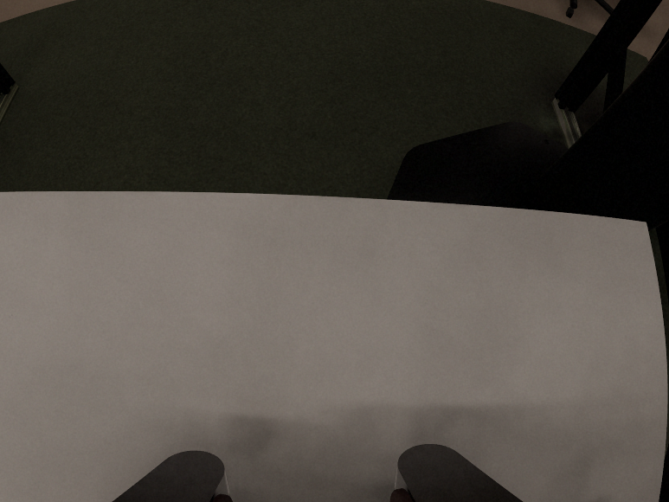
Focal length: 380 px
Depth reading at the spot at pixel (x=11, y=93) in mm? -> 979 mm
How far is the spot at pixel (x=193, y=112) from where the picture was taken in mm? -> 1000 mm
From the camera, how far is the spot at pixel (x=483, y=176) in mm? -> 685 mm
Distance from the spot at pixel (x=64, y=140) to the spot at pixel (x=653, y=396) in mm? -> 1376 mm
Which one is closer up, the spot at pixel (x=64, y=140) or the spot at pixel (x=653, y=396)? -> The spot at pixel (x=653, y=396)
How far away from the viewer does the spot at pixel (x=504, y=33) sit in mm? -> 1234 mm
Estimate depth: the spot at pixel (x=205, y=414). Report lengths in mm. -> 136 mm
